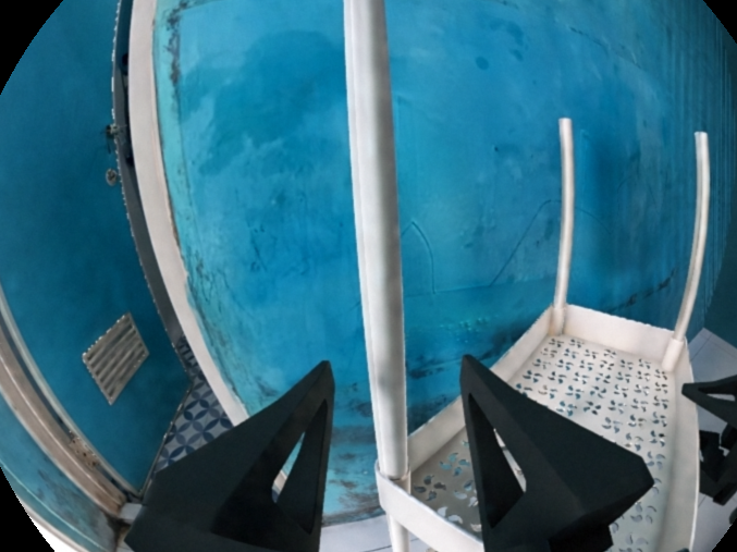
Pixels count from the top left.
What's the left-right separation from the fingertips to the white pole located at <698, 257>?
[A] 318 millimeters left
[B] 318 millimeters right
B

offset fingertips→the spot at <377, 0>, gripper frame, all three axes
[A] 8 millimeters left, 137 millimeters up, 28 millimeters forward
[B] 8 millimeters left, 137 millimeters down, 28 millimeters forward
A

How far must the fingertips go to be at the spot at <575, 272>?
[A] 442 millimeters
[B] 628 millimeters
A

